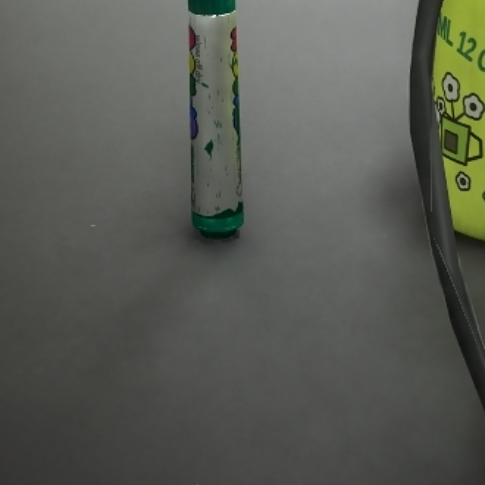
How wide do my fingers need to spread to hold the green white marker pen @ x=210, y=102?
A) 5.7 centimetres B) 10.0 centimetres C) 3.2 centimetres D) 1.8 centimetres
D
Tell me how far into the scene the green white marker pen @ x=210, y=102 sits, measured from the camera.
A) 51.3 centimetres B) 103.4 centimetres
A
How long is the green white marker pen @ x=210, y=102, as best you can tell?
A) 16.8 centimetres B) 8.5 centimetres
B
